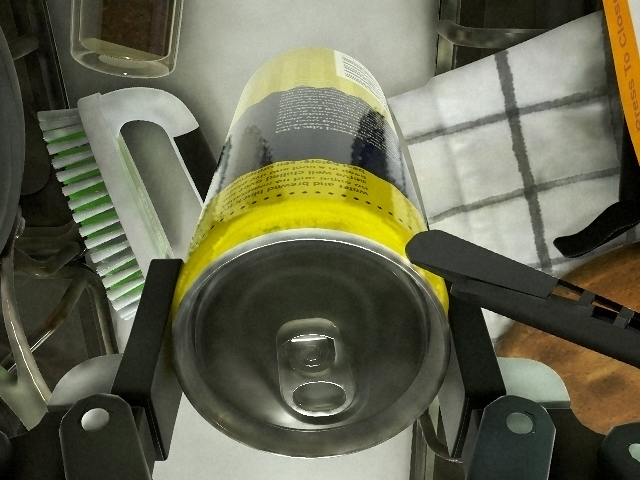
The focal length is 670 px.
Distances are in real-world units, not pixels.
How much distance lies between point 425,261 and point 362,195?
0.044m

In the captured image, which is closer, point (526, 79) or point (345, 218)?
point (345, 218)

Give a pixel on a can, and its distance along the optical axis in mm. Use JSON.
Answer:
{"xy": [329, 341], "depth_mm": 130}

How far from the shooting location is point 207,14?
0.292m

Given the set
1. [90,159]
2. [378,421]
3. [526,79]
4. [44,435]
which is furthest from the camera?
[90,159]

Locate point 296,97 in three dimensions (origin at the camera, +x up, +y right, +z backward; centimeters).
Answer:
(3.9, -0.6, -18.5)

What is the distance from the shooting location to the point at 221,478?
42.6 cm

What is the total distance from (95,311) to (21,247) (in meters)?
0.051

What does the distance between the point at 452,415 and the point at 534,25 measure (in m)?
0.242

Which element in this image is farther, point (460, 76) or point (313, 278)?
point (460, 76)

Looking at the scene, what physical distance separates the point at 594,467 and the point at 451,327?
0.034 m

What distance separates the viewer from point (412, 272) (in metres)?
0.120

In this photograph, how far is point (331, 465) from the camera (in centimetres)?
42.1

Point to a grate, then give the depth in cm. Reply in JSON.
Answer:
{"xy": [39, 43], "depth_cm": 29.3}

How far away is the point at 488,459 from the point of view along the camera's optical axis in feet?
0.343

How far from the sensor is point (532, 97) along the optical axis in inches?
10.63

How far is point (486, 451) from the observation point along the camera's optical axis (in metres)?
0.105

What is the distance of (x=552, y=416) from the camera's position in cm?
11.7

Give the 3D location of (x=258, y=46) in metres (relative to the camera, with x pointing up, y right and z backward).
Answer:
(0.086, -0.027, -0.298)
